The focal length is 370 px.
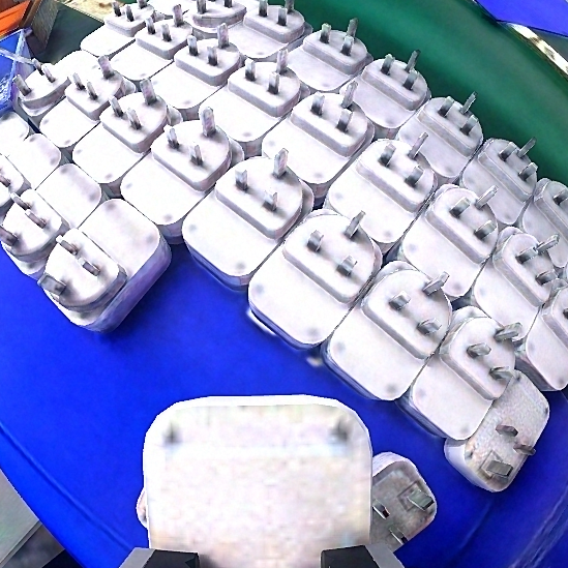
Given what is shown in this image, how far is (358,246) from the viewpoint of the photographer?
0.690ft

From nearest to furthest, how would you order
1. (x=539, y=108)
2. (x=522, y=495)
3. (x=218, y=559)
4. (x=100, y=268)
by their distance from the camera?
(x=218, y=559) → (x=100, y=268) → (x=522, y=495) → (x=539, y=108)

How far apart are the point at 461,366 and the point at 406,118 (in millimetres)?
187

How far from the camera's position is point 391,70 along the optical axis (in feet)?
0.847

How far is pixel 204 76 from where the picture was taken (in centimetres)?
24.6

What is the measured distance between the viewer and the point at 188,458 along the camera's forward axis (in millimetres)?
73

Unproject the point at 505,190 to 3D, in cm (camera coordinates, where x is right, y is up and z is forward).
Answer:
(17.3, 7.7, 24.7)

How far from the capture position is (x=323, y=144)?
0.242 meters

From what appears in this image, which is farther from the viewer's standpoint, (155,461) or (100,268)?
(100,268)

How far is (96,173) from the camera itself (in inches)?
8.85

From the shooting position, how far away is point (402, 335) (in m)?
0.198

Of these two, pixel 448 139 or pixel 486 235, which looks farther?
pixel 448 139

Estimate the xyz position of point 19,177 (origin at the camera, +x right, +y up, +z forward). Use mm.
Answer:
(-189, 83, 210)

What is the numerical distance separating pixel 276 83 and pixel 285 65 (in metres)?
0.028

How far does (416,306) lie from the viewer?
20.3 centimetres

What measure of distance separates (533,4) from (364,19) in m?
0.427

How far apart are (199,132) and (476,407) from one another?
25.0 cm

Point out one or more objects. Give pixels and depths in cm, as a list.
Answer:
- white electrical adapter (129,259): 20.9 cm
